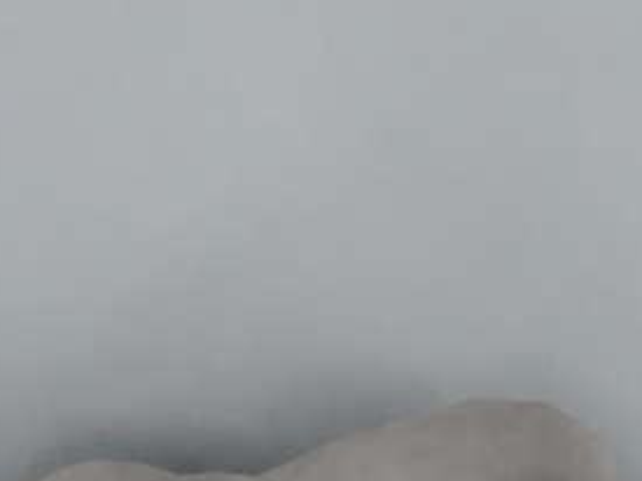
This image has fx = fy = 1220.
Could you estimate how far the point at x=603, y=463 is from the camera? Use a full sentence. From the lens, the point at x=603, y=463 is about 14.1 cm away.
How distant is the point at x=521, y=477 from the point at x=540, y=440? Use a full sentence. The actual distance between the point at x=540, y=440 and the point at x=521, y=477 is close to 0.8 cm.
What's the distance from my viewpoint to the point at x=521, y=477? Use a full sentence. Looking through the camera, the point at x=521, y=477 is about 12.5 cm away.
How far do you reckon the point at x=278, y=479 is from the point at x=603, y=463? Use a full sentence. From the point at x=278, y=479 to the point at x=603, y=463 it is 3.7 cm.
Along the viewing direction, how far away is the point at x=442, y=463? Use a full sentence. The z-distance from the camera to the point at x=442, y=463 is 12.7 cm.
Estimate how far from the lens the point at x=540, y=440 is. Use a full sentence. The estimated depth of the point at x=540, y=440 from the camera is 13.1 cm.
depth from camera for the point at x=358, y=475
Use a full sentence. The picture puts the point at x=358, y=475 at a depth of 12.9 cm.
